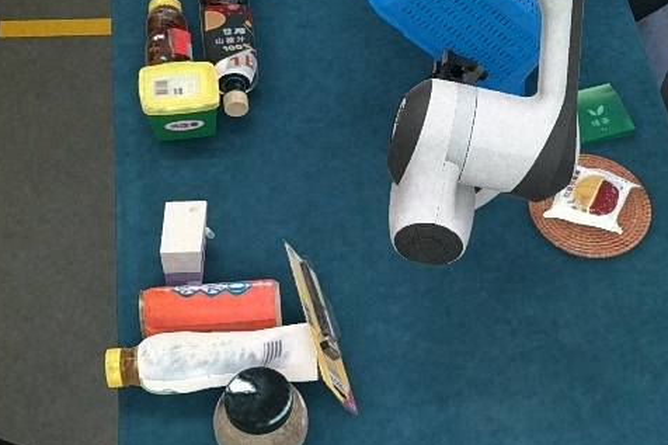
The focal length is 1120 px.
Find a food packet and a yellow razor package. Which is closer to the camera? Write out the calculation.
Food packet: pixel (609, 193), depth ≈ 137.9 cm
Yellow razor package: pixel (326, 329), depth ≈ 118.5 cm
Compare the depths: 118.5 < 137.9
Closer: yellow razor package
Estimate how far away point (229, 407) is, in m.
1.091
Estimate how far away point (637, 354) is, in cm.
129.6
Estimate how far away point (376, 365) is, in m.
1.244
